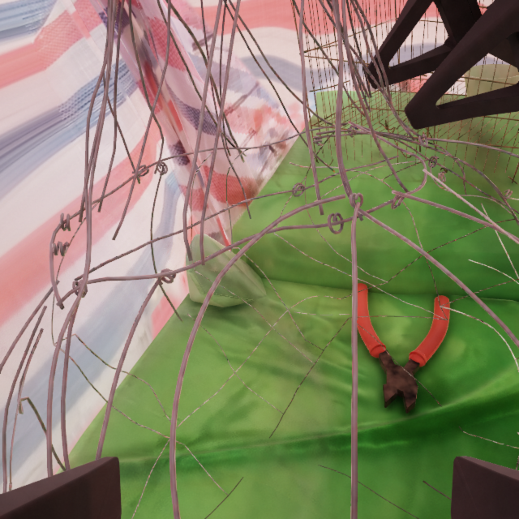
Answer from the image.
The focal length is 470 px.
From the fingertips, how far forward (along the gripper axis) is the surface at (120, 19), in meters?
About 0.075 meters along the axis.
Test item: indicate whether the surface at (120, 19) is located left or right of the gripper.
Hmm, left.
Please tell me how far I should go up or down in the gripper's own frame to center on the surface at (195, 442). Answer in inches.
Shift 6.5 inches down.
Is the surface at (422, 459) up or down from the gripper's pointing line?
Move the gripper down.
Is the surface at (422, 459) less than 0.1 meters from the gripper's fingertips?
no
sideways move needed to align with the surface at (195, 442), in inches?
Should be 2.5 inches to the left.
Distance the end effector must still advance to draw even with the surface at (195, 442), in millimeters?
About 314 millimeters.
